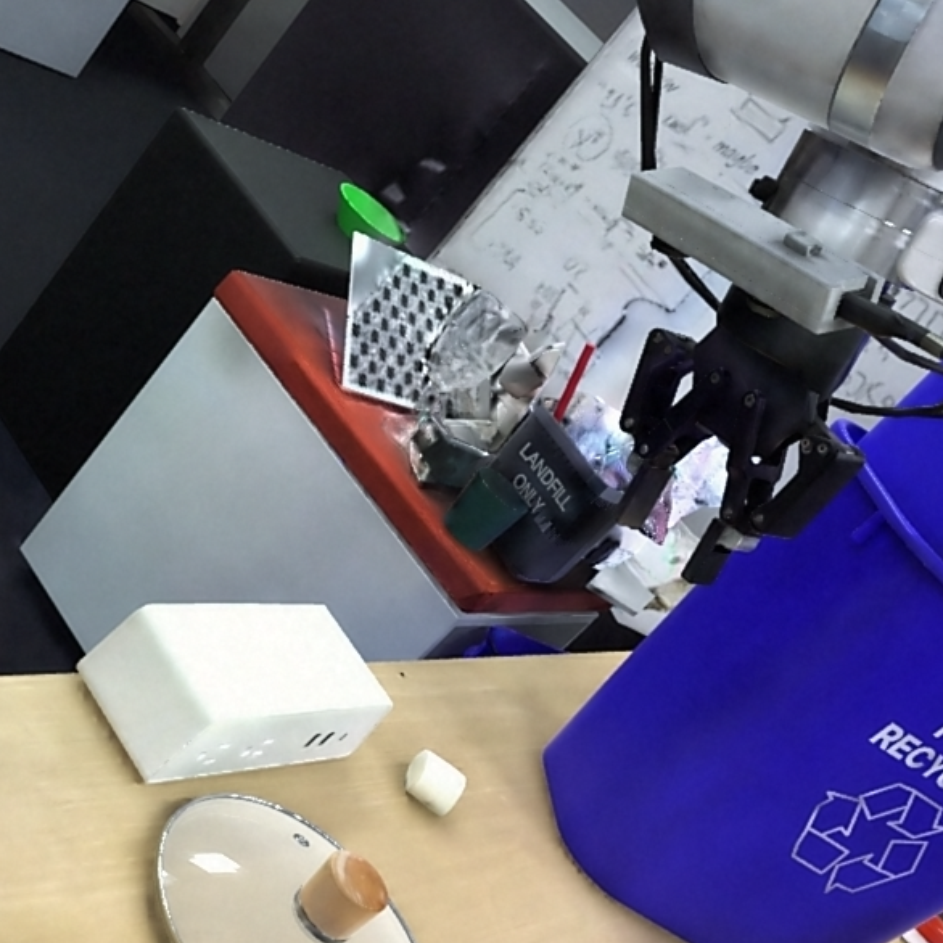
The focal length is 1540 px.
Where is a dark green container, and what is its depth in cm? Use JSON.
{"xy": [496, 507], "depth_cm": 175.8}
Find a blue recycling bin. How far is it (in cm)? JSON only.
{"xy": [869, 687], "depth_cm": 89.5}
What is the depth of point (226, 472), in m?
1.98
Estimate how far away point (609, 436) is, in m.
1.83
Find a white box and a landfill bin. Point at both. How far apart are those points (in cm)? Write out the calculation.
White box: at (169, 673), depth ≈ 77.1 cm
Landfill bin: at (570, 525), depth ≈ 177.2 cm
Offset in the image plane ≈ 41.3 cm
Depth offset = 177.2 - 77.1 = 100.1 cm
Straight-line distance = sqrt(offset in the image plane^2 + depth offset^2) = sqrt(41.3^2 + 100.1^2) = 108.3 cm
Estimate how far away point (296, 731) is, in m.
0.83
